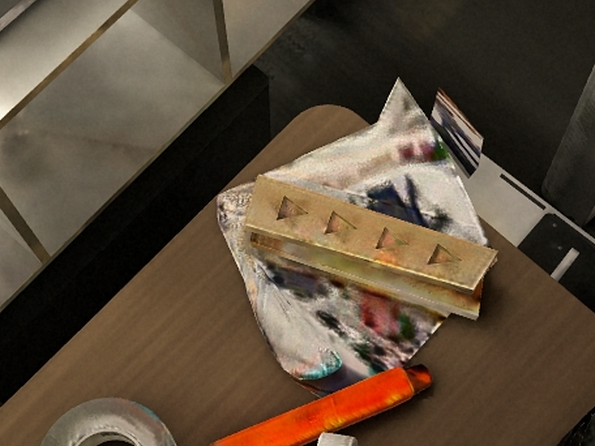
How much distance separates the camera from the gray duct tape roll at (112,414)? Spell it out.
Eighty-one centimetres
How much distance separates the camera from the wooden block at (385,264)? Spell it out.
Eighty-five centimetres
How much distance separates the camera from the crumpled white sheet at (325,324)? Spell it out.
Eighty-eight centimetres
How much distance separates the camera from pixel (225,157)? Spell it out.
One hundred thirty centimetres
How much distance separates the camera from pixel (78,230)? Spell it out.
One hundred fifteen centimetres
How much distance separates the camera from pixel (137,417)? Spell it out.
Eighty-one centimetres
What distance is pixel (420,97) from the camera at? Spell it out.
One hundred seventy-five centimetres
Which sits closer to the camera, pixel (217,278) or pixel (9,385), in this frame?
Pixel (217,278)
